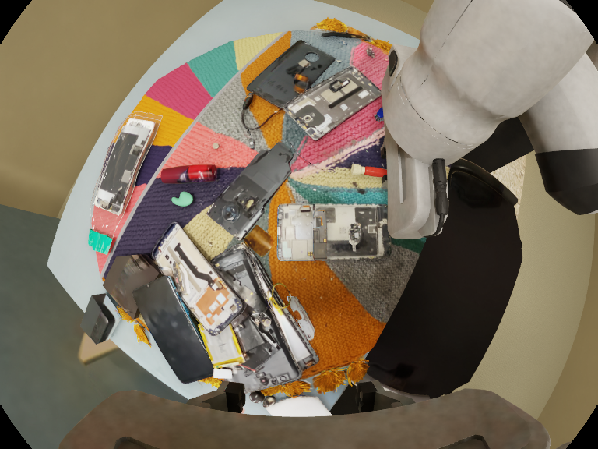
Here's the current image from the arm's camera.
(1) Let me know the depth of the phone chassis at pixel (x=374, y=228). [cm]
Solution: 31.3
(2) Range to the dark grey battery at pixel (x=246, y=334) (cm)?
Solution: 28.3
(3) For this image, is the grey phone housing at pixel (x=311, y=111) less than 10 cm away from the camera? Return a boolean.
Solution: False
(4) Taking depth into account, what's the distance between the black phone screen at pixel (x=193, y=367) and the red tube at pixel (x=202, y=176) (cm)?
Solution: 27.1
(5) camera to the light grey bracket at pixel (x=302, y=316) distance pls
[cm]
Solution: 29.8
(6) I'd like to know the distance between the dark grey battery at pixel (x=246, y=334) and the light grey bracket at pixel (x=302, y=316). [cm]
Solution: 7.7
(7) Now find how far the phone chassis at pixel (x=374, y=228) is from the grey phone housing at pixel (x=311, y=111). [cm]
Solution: 19.5
